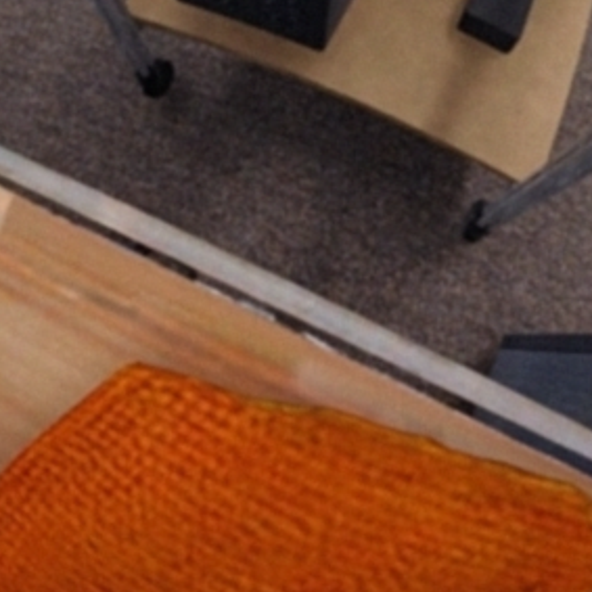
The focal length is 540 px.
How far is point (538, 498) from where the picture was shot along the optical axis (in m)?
0.075

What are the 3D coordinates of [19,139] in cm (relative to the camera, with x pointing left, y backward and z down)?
(36.4, -63.3, -21.0)

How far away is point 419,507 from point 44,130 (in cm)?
70.5

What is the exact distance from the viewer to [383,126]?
2.091ft

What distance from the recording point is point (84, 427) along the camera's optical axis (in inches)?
2.98

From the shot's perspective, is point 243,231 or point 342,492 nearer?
point 342,492

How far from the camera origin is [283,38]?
46.7 centimetres

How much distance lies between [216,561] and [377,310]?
0.559 m

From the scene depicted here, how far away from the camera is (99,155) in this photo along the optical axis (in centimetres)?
63.1

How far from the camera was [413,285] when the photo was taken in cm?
61.9

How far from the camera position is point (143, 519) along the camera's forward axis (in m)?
0.070

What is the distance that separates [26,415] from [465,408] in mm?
588

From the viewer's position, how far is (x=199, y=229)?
62.3cm

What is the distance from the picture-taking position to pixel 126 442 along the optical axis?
0.074 m

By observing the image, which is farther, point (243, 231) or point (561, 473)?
point (243, 231)

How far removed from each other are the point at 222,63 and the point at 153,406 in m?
0.652

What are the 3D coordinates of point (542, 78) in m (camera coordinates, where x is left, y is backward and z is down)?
(-0.244, -0.467, -0.214)

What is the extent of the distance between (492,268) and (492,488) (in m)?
0.588

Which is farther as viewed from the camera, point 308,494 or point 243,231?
point 243,231

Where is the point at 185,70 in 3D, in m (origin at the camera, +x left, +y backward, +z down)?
(0.140, -0.643, -0.290)

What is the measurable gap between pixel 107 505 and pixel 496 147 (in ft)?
1.547
